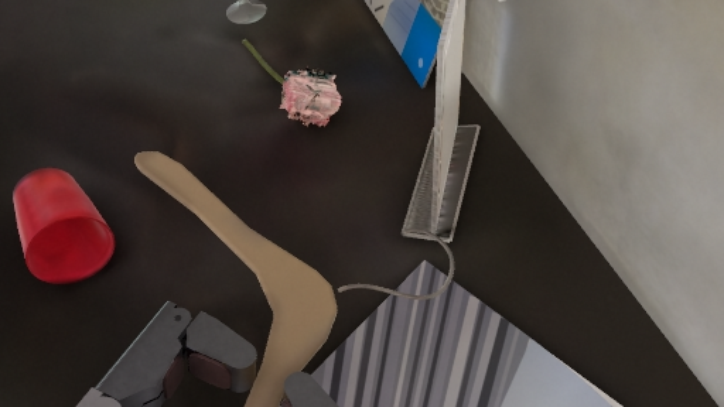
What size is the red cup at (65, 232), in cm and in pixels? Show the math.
True size ≈ 11.2 cm
Opposite edges: (49, 168), (77, 281)
Apparent size = √((77 − 49)² + (281 − 168)²) = 116 px
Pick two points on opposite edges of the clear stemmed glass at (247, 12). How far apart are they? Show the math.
True size ≈ 5.3 cm
Opposite edges: (226, 12), (265, 12)
Apparent size = 265 − 226 = 39 px
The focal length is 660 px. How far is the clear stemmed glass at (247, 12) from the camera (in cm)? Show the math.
Depth = focal length × true size ÷ apparent size = 660 × 5.3 ÷ 39 = 89.7 cm
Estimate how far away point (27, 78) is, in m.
0.81
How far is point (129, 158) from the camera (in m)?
0.71
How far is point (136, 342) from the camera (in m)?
0.43
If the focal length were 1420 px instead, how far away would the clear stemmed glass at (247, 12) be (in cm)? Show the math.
Depth = focal length × true size ÷ apparent size = 1420 × 5.3 ÷ 39 = 193.0 cm
